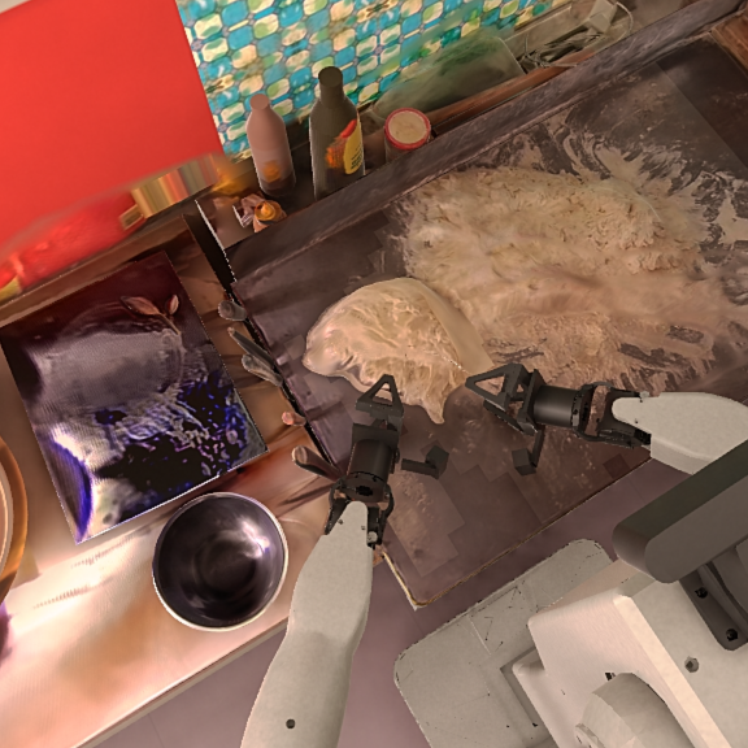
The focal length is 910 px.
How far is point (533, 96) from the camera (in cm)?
149.8
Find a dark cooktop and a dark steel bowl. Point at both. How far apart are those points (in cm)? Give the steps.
Dark cooktop: pixel (131, 378), depth ≈ 138.1 cm
Dark steel bowl: pixel (208, 543), depth ≈ 133.3 cm
Difference across the image ≈ 27.0 cm
Depth difference = 138.1 − 133.3 = 4.8 cm
Distance = √(difference across the image² + depth difference²) = √(27.0² + 4.8²) = 27.4 cm
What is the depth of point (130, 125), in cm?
127.7
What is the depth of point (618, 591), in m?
0.626
